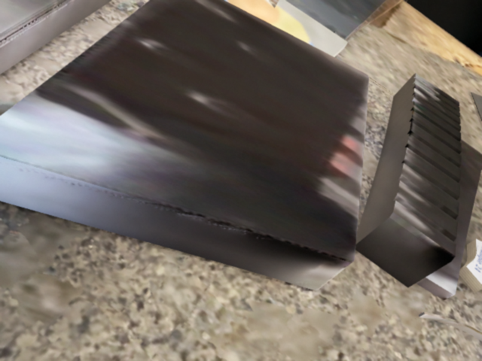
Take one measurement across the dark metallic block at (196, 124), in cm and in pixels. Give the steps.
Physical span ≈ 24.3 cm
Opposite edges: (44, 81), (362, 171)
Apparent span = √((362 − 44)² + (171 − 81)²) = 330 px
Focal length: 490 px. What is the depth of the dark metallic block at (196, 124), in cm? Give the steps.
Depth = focal length × physical span / apparent span = 490 × 24.3 / 330 = 36.1 cm
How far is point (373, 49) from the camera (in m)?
0.619
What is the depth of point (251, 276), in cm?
36.2
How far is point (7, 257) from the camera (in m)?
0.304
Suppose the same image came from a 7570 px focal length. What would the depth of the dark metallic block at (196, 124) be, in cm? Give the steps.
Depth = focal length × physical span / apparent span = 7570 × 24.3 / 330 = 557.4 cm
